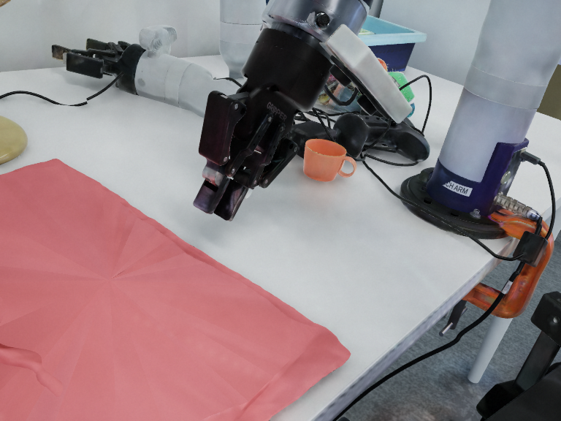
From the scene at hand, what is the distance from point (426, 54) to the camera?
1.61 m

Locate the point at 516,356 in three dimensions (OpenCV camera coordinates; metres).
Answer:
(0.720, 0.444, 1.730)

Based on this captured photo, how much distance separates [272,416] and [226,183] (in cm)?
20.8

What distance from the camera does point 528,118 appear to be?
0.68 metres

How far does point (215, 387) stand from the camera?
0.40 metres

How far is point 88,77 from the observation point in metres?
0.97

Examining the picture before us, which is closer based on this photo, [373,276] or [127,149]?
[373,276]

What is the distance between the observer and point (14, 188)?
584 mm

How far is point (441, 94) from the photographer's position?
1347 millimetres

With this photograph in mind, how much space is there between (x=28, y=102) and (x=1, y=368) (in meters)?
0.54

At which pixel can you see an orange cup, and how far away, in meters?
(316,168), 0.763 meters

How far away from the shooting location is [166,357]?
0.41m

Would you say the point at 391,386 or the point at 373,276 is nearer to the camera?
the point at 373,276

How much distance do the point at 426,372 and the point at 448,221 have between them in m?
1.01

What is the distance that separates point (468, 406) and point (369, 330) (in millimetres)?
1151

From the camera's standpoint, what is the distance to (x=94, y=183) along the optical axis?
0.63 metres

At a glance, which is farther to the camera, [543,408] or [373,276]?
[373,276]

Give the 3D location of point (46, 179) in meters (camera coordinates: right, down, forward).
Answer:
(-0.253, -0.034, 0.614)
